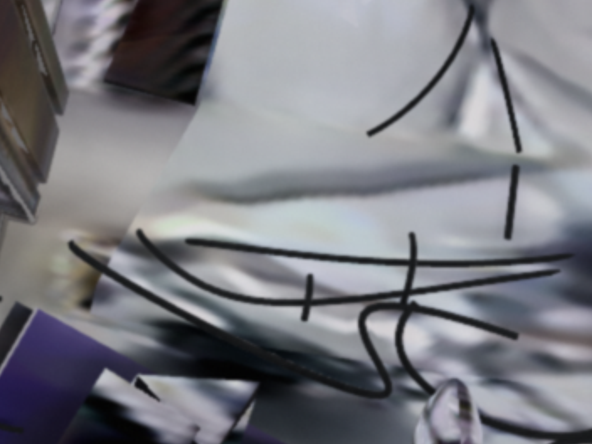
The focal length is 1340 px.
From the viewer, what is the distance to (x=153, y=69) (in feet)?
2.306

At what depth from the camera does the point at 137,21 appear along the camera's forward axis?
70.6 cm

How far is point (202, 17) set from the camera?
2.332 feet

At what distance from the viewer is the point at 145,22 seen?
70.6 cm

